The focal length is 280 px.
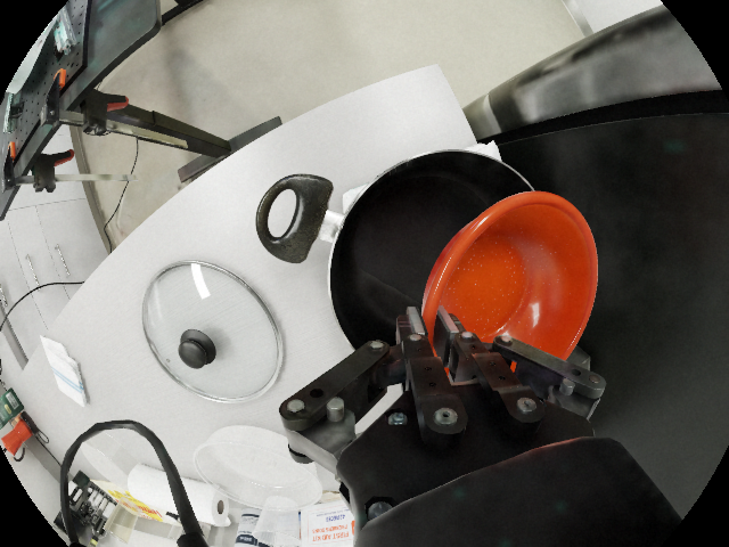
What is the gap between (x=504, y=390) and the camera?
75mm

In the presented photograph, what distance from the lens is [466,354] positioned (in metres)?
0.108

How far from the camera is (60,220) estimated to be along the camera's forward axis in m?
0.755

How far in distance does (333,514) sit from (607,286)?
689mm

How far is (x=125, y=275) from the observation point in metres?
0.331

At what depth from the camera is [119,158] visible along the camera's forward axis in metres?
1.034

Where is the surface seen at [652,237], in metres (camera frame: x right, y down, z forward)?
(0.279, -0.035, 0.163)

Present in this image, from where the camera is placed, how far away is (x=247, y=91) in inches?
40.48

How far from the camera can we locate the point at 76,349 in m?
0.363

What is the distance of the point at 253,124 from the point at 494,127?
1116 millimetres

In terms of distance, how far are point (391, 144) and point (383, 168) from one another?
32 mm

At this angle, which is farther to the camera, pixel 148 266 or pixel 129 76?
pixel 129 76

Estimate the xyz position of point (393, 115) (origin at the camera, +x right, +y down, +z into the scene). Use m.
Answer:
(0.036, -0.194, 0.302)

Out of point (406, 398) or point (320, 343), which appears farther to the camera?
point (320, 343)

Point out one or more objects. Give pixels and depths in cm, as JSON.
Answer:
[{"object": "drawer", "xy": [73, 244], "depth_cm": 82.2}, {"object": "white towel", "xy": [64, 365], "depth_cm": 35.3}, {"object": "clear plastic container", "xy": [255, 452], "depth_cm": 44.0}]

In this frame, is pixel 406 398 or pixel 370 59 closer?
pixel 406 398

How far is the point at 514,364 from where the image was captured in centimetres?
21.2

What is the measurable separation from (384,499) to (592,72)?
1.051ft
